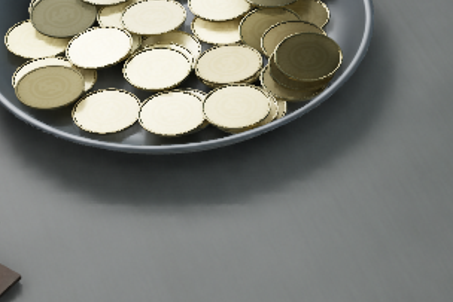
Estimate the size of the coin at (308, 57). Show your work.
Actual size ≈ 3.4 cm
Edge pixels: (274, 57), (342, 57)
Size in the image = 342 - 274 = 68 px
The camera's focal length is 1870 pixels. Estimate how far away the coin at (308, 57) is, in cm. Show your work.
Depth = focal length · actual size / size in the image = 1870 · 3.4 / 68 = 93.5 cm
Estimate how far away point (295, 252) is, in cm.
83.6
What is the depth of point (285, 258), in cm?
83.3
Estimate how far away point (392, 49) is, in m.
0.946
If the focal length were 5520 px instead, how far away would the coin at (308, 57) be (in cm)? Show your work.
Depth = focal length · actual size / size in the image = 5520 · 3.4 / 68 = 276.0 cm
